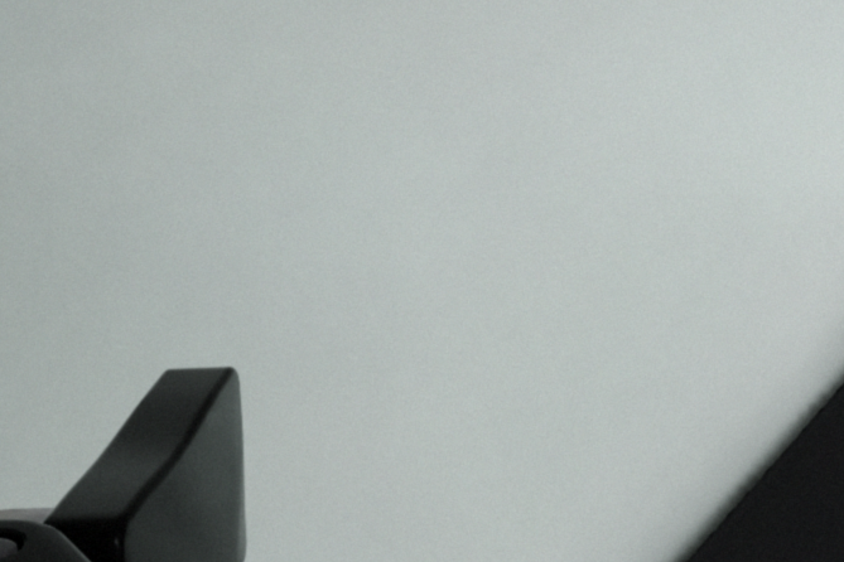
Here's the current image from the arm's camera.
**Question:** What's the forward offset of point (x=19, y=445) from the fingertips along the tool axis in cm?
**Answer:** 16.1cm

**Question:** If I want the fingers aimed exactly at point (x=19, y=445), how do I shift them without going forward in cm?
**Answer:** 14.0cm left, then 7.8cm down

